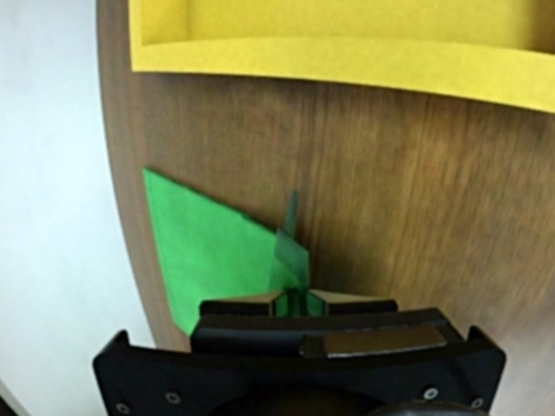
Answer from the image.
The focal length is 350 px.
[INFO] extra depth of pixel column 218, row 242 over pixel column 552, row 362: 19.5 centimetres
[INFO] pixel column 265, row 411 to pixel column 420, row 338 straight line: 4.1 centimetres
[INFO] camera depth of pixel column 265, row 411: 6.4 centimetres
